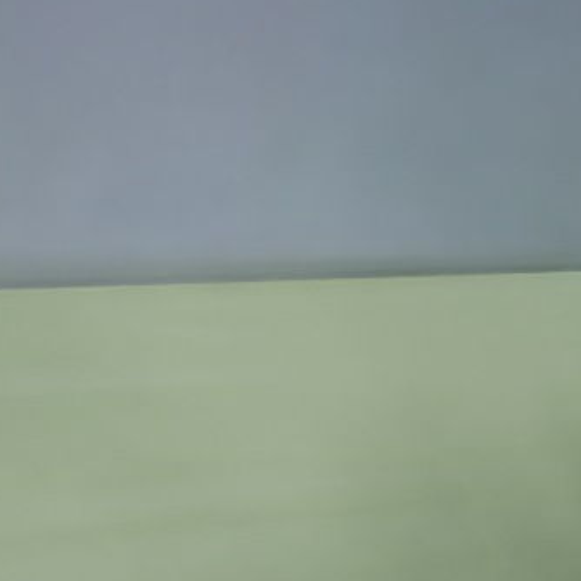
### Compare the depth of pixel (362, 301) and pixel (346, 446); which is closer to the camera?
pixel (346, 446)

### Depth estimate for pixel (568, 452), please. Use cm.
56.6

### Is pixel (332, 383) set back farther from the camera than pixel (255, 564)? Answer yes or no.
Yes

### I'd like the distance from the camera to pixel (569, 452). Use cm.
56.7

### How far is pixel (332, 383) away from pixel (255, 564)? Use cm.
12.5

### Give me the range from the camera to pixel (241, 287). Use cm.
64.5

